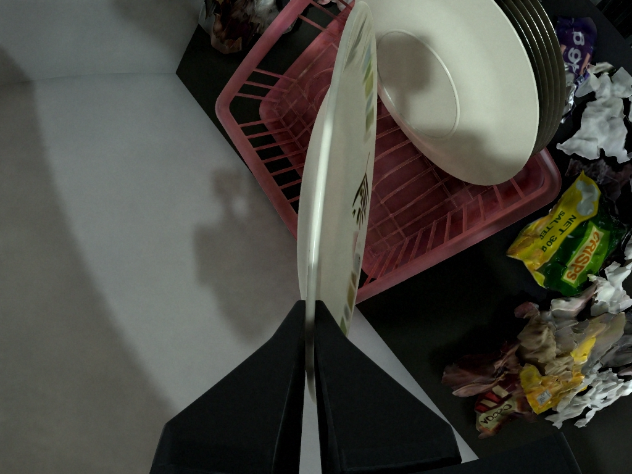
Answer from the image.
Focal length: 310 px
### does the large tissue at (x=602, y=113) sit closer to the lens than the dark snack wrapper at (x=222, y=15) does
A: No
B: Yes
B

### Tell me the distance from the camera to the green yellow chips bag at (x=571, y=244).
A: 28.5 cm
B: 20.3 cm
A

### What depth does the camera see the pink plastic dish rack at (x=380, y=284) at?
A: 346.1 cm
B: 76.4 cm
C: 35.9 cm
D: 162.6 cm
C

